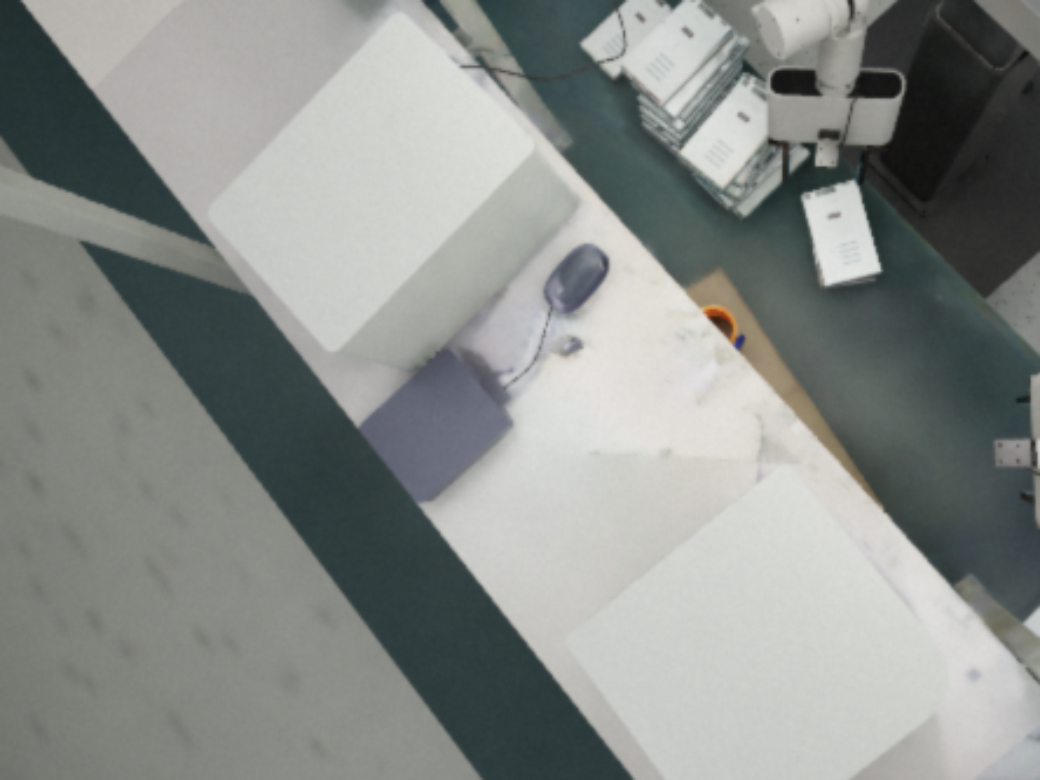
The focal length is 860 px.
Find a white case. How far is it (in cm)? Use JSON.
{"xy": [746, 659], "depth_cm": 78.7}
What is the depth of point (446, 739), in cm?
207.8
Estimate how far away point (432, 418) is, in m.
1.036
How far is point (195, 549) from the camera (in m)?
2.230
